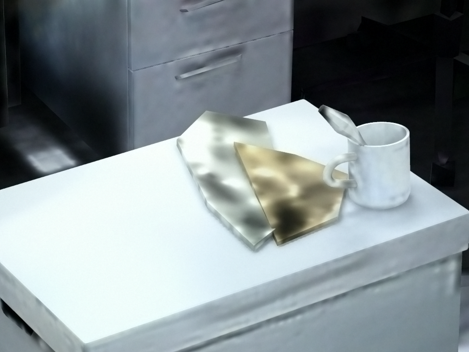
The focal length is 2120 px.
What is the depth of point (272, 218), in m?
2.37
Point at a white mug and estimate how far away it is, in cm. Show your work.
Location: (385, 155)
Edges: (366, 123), (366, 208)
Apparent span = 208 - 123 = 85 px
True span: about 9.9 cm
Depth = focal length * true span / apparent span = 2120 * 9.9 / 85 = 246.9 cm
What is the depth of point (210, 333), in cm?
226.4
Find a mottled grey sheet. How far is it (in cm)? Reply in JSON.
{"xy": [230, 181], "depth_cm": 244.9}
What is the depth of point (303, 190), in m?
2.42
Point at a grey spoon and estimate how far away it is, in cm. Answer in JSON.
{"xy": [342, 127], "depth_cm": 234.6}
